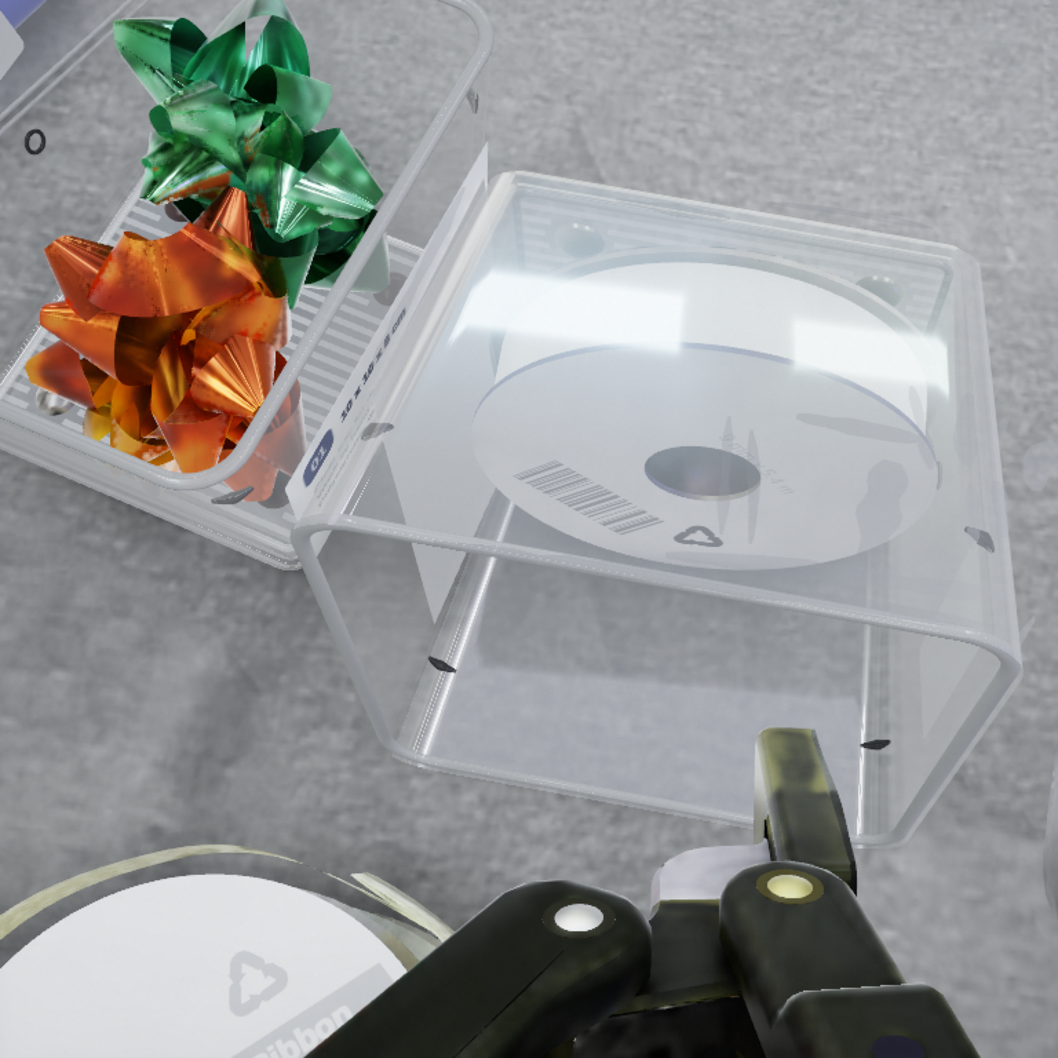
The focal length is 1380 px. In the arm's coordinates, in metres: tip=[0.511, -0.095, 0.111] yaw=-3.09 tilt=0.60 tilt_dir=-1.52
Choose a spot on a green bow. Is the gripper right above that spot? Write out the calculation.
Green bow: at (236, 116)
Spot straight below the gripper: (830, 891)
Offset right in the picture ≈ -0.116 m
Offset up in the picture ≈ 0.127 m
Picture right, in the arm's axes = (cos(yaw), sin(yaw)) = (cos(-3.09), sin(-3.09)) = (-0.999, -0.052)
Picture up, in the arm's axes = (-sin(yaw), cos(yaw)) = (0.052, -0.999)
Move = offset right × picture right + offset up × picture up = -0.116 × (-0.999, -0.052) + 0.127 × (0.052, -0.999) = (0.122, -0.121) m
Goal = tip + move = (0.511, -0.095) + (0.122, -0.121) = (0.633, -0.216) m
Distance to move = √(0.122² + (-0.121)²) = 0.172 m
Lined up (within 0.02 m)? 0.172 ≥ 0.02, so no
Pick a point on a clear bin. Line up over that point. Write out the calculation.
Clear bin: at (576, 593)
Spot straight below the gripper: (830, 891)
Offset right in the picture ≈ -0.052 m
Offset up in the picture ≈ 0.057 m
Picture right, in the arm's axes = (cos(yaw), sin(yaw)) = (cos(-3.09), sin(-3.09)) = (-0.999, -0.052)
Picture up, in the arm's axes = (-sin(yaw), cos(yaw)) = (0.052, -0.999)
Move = offset right × picture right + offset up × picture up = -0.052 × (-0.999, -0.052) + 0.057 × (0.052, -0.999) = (0.055, -0.054) m
Goal = tip + move = (0.511, -0.095) + (0.055, -0.054) = (0.566, -0.149) m
Distance to move = √(0.055² + (-0.054)²) = 0.077 m
Lined up to begin with (within 0.02 m)? 0.077 ≥ 0.02, so no
